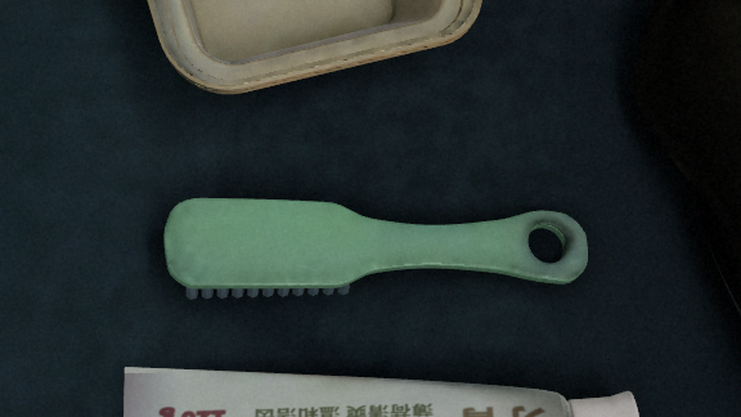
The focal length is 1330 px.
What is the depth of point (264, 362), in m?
0.499
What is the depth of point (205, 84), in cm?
49.6
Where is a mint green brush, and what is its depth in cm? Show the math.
Pixel: (224, 237)
Edges: (164, 249), (586, 237)
Size in pixels = √((586 − 164)² + (249 − 237)²) = 422 px
Real size ≈ 16.6 cm
Distance = focal length × real size ÷ size in pixels = 1330 × 16.6 ÷ 422 = 52.3 cm
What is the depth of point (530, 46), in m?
0.564
